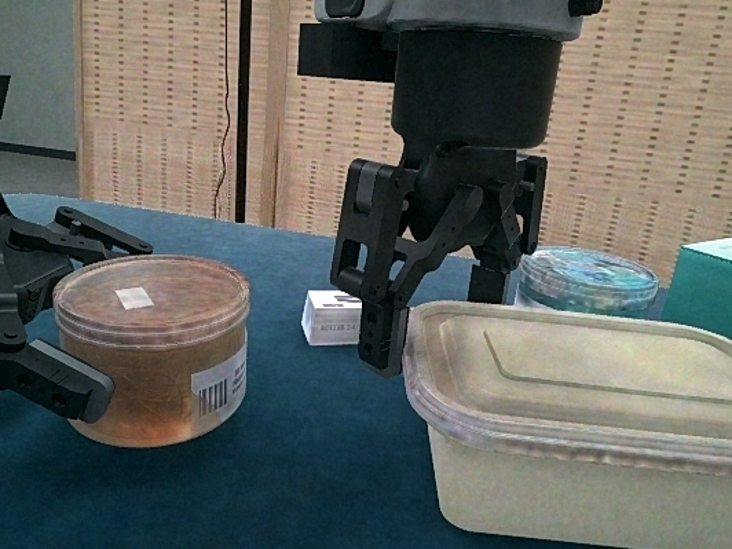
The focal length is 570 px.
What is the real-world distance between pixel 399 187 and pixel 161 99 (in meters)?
1.074

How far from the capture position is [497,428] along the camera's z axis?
0.706 feet

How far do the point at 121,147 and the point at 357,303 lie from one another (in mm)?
987

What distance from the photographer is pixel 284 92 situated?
3.639ft

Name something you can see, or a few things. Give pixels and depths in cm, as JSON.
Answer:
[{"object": "round jar", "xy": [165, 383], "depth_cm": 23.6}]

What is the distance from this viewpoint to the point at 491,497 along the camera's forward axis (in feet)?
0.799

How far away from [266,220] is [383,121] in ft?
1.059

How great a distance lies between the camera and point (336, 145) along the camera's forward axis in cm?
113.3

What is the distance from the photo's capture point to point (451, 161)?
0.852 ft

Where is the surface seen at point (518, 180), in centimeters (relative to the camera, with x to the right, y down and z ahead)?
(8.6, -5.3, 32.2)

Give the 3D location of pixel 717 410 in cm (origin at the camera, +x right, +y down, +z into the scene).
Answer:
(14.5, 5.6, 24.2)

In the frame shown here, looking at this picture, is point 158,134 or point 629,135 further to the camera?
point 158,134

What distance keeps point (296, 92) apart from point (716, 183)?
785mm

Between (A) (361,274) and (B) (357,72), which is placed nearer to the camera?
(A) (361,274)

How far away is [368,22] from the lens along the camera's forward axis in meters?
0.269

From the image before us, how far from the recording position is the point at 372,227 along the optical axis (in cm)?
23.8

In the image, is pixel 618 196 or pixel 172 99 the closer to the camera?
pixel 618 196

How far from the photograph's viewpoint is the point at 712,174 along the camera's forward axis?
3.327 feet
